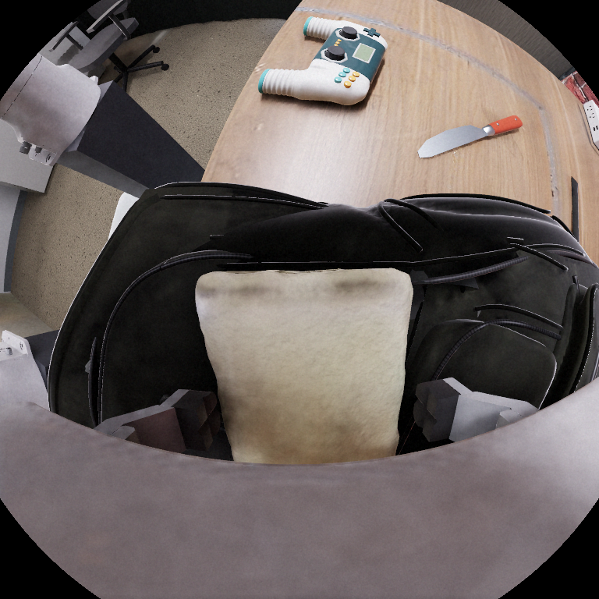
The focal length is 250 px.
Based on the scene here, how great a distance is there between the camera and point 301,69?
0.20 meters

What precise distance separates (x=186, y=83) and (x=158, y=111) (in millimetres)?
251

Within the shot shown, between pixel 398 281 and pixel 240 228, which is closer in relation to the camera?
pixel 398 281

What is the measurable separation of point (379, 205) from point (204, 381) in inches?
4.79

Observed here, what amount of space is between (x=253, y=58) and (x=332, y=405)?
1.78 metres

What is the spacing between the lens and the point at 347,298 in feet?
0.28

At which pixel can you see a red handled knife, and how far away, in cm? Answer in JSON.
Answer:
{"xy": [443, 145], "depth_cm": 20.0}

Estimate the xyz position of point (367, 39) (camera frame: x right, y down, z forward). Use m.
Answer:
(0.076, -0.290, 0.158)

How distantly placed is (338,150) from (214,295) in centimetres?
20.1

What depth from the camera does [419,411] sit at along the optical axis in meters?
0.08

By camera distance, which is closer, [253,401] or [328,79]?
[253,401]

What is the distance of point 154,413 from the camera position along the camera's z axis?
0.06m

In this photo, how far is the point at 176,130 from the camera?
1.04 metres

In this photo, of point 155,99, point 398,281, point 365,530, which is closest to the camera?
point 365,530

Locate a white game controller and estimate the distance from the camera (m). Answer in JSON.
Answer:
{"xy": [337, 65], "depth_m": 0.163}

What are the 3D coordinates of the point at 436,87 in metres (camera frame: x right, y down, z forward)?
(0.172, -0.266, 0.195)

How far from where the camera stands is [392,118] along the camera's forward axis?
0.20m

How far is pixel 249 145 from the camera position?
0.21 metres

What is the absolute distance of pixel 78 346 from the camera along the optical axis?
88 mm
